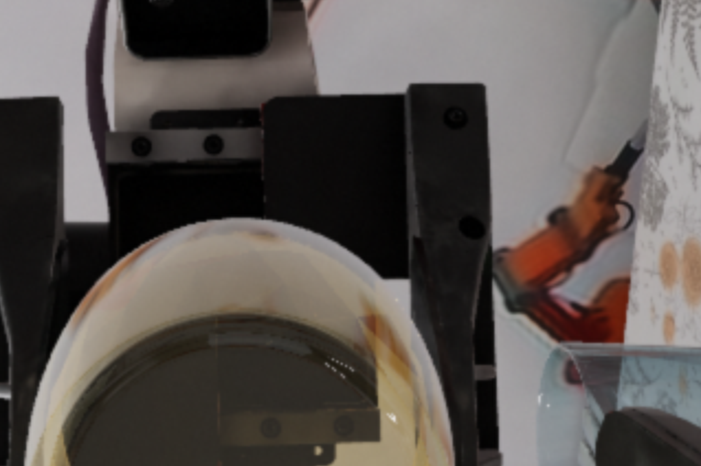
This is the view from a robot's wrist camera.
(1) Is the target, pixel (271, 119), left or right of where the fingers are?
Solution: right
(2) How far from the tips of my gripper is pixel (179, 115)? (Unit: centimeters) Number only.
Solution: 19.7
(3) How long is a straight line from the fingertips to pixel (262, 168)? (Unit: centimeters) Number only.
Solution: 18.6
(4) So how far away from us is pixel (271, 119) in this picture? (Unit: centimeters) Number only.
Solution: 31.8
